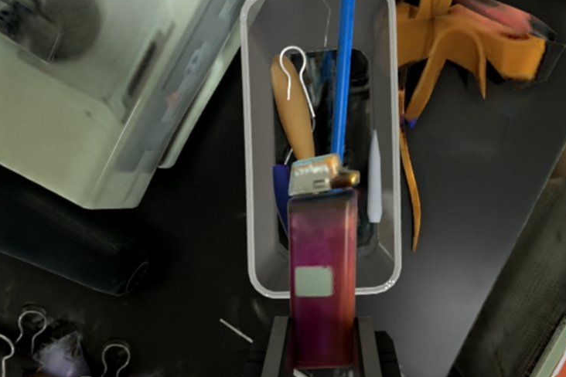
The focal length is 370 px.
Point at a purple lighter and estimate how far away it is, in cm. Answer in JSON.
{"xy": [329, 242], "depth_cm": 12.3}
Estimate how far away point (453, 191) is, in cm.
24.3
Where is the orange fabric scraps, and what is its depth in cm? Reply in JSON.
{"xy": [456, 36], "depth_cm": 21.8}
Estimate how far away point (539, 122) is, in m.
0.24
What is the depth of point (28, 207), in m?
0.21
